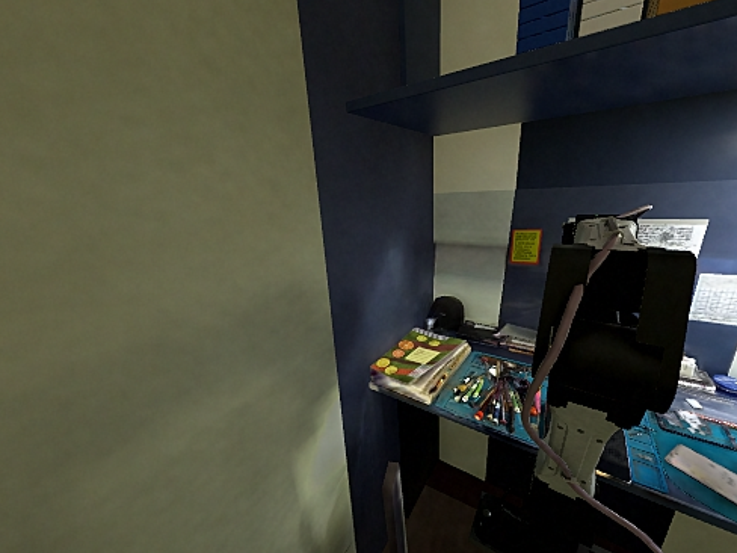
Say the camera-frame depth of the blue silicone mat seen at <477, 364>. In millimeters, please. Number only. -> 822
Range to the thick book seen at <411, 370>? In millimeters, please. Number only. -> 775
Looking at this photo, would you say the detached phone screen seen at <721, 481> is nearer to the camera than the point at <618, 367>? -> no
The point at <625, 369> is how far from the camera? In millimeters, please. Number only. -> 190
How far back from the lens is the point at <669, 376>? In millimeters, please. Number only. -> 175
